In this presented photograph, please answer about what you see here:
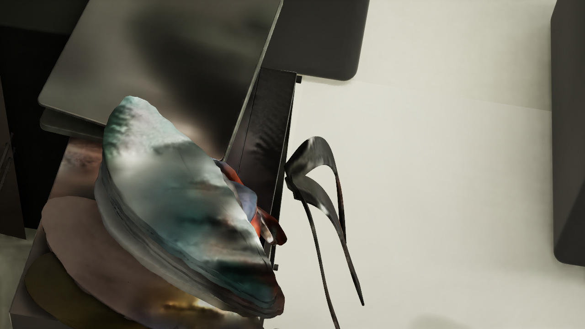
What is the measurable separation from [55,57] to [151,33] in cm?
15.6

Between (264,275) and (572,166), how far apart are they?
845mm

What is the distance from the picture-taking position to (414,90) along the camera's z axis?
6.732ft

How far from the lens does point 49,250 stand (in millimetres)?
1239

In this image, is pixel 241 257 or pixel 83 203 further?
pixel 83 203

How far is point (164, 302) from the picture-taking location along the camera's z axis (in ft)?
3.873

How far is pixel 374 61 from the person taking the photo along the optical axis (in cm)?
209.1

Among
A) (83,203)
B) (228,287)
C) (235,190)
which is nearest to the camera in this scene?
(228,287)

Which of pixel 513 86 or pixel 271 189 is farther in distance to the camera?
pixel 513 86

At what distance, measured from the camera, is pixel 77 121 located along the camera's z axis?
1344 millimetres

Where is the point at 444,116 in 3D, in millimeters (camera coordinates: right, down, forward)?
(264, -84, 2017)

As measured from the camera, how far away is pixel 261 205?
1.302 meters

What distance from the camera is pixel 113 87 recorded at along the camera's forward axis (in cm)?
134.7

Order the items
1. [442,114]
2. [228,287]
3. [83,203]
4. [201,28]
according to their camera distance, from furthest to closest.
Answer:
[442,114] → [201,28] → [83,203] → [228,287]

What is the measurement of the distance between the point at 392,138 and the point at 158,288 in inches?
33.75

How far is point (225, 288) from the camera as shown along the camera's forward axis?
1.101 m

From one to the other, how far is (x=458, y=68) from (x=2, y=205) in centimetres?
85.4

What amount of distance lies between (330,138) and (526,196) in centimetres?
33.9

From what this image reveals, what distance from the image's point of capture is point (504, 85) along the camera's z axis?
2.078 m

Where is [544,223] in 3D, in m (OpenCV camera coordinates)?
(0.409, 0.096, 1.881)

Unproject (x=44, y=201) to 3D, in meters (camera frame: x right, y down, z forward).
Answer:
(-0.370, 0.055, 1.729)

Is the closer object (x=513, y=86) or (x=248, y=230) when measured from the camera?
(x=248, y=230)

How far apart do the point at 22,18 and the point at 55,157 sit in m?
0.251
